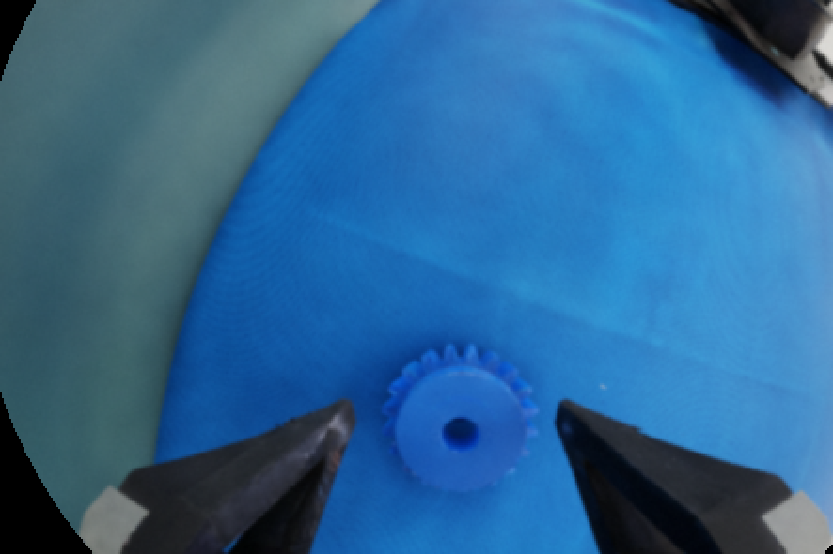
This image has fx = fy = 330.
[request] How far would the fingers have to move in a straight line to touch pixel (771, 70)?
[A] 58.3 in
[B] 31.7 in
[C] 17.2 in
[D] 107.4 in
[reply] C
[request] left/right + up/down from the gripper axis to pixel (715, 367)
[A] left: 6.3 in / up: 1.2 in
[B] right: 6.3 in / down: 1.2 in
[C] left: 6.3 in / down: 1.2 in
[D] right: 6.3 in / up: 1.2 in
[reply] B
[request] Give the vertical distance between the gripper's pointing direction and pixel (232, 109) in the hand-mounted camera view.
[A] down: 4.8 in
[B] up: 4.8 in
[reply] B
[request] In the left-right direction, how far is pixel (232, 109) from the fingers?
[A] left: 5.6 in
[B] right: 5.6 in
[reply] A
